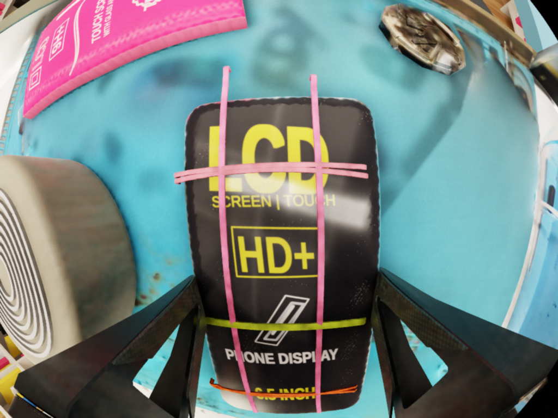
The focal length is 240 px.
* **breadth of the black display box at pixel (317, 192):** 7.5 centimetres
